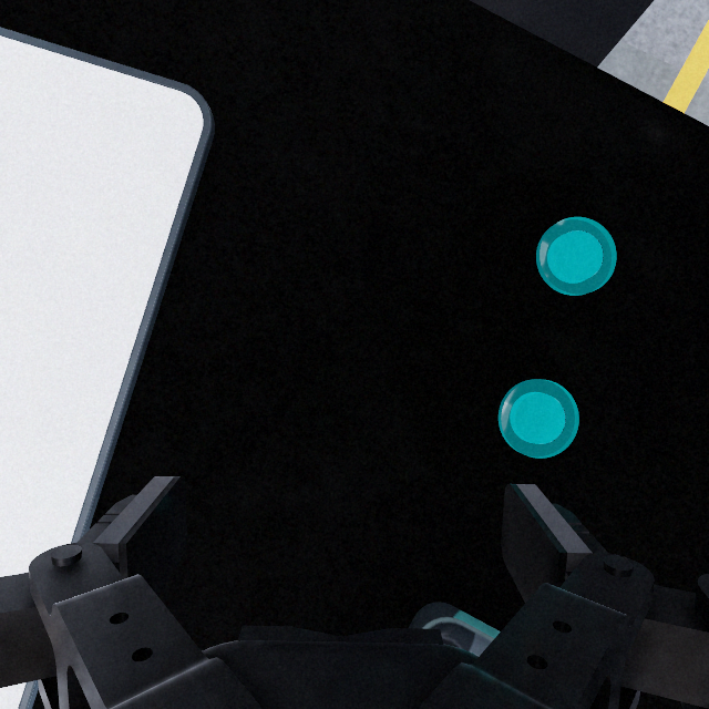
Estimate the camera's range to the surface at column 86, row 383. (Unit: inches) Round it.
7 in
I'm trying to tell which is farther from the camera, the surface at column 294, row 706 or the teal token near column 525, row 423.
the teal token near column 525, row 423
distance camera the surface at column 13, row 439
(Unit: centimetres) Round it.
19 cm
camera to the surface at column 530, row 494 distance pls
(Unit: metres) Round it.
0.13 m
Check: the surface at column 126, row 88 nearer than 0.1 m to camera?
no
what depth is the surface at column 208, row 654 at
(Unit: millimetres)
76 mm
